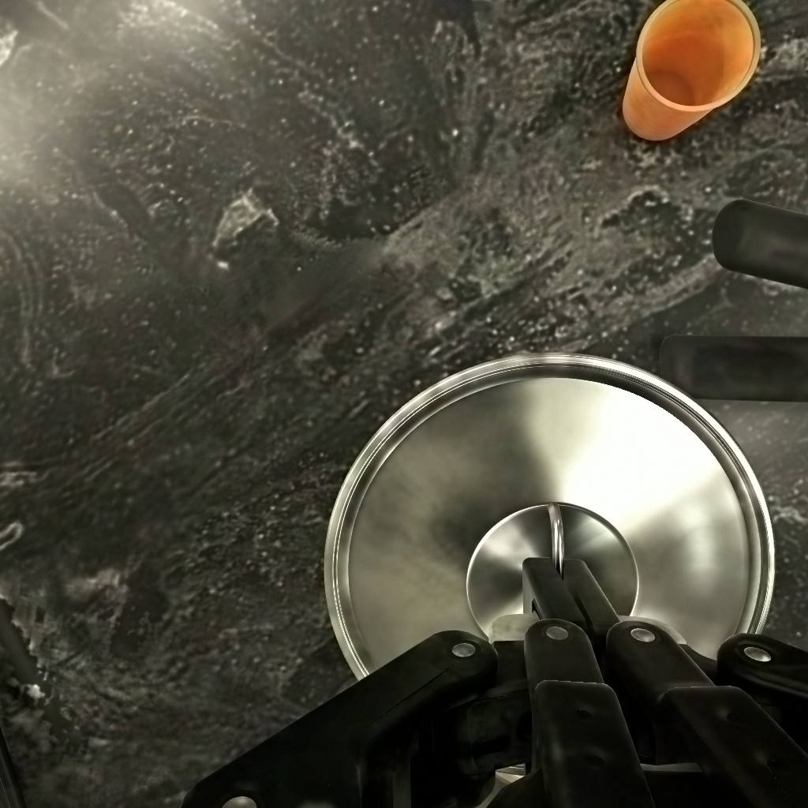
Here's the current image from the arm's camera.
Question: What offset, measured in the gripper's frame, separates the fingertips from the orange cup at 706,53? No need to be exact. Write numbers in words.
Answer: eight centimetres to the right, seventeen centimetres up, twelve centimetres forward

